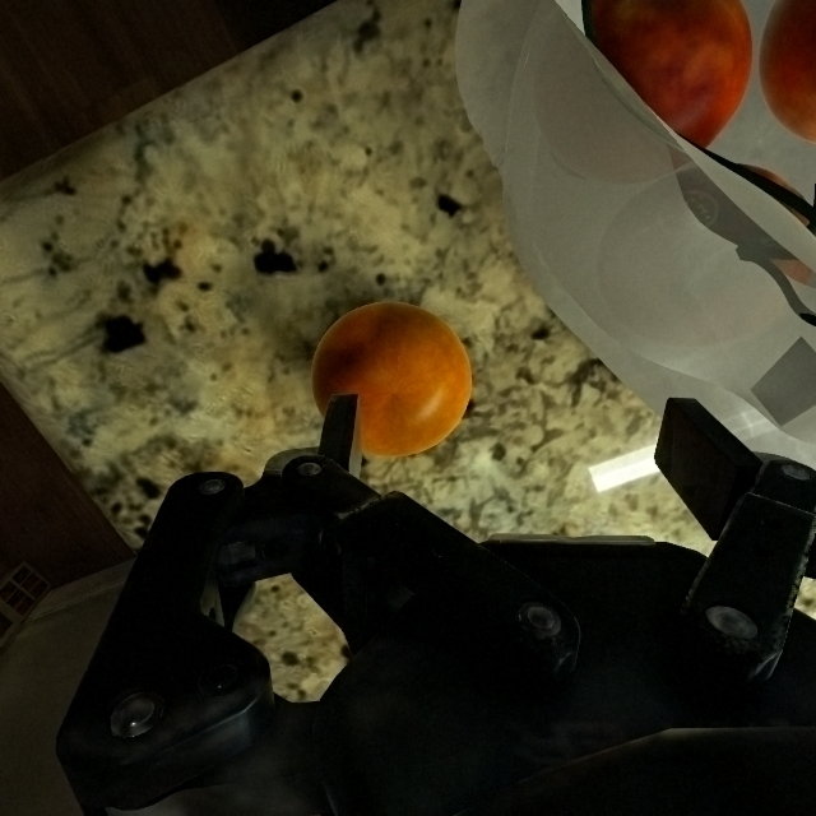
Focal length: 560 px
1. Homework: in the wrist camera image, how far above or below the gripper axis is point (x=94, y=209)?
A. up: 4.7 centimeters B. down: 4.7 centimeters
A
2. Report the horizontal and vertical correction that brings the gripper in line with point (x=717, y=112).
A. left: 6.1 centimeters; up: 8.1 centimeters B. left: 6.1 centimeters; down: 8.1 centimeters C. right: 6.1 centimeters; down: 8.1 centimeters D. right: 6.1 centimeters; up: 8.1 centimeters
D
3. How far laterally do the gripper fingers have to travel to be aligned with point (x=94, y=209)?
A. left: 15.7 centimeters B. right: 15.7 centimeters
A
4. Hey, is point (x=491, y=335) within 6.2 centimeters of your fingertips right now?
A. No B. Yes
A
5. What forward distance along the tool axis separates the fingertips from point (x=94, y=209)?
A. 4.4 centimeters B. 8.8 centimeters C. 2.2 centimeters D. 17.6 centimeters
B
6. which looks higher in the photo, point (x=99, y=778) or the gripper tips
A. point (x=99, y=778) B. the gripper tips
B
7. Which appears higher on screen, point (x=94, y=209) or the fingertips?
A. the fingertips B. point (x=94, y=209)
B
